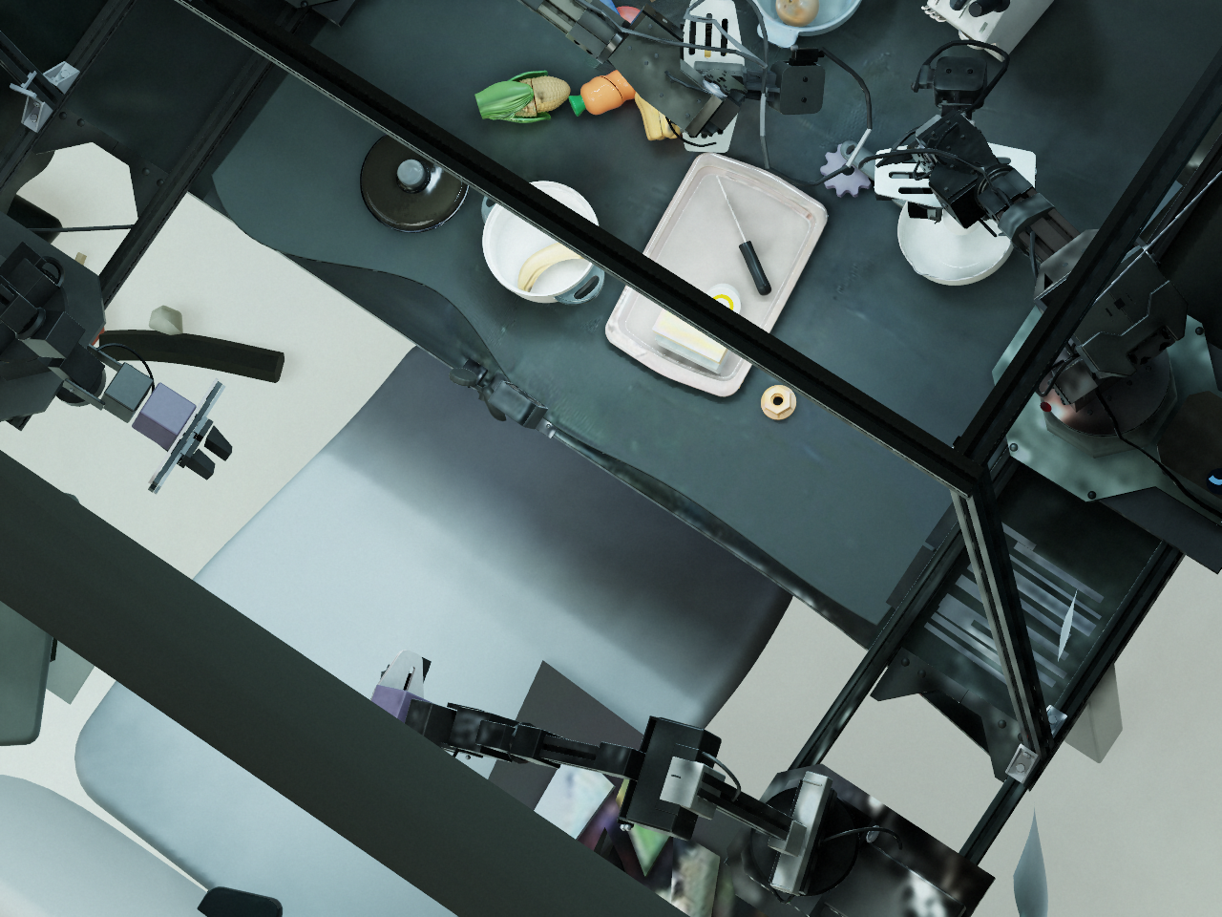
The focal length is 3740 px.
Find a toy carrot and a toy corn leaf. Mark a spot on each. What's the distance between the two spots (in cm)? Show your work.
Toy carrot: at (599, 95), depth: about 369.0 cm
Toy corn leaf: at (501, 94), depth: about 369.5 cm
Difference across the image: about 9.6 cm
Depth difference = 369.5 - 369.0 = 0.5 cm
Distance = sqrt(difference across the image^2 + depth difference^2) = sqrt(9.6^2 + 0.5^2) = 9.6 cm
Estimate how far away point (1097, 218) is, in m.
3.624
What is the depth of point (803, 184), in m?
3.550
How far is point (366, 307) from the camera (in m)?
3.719
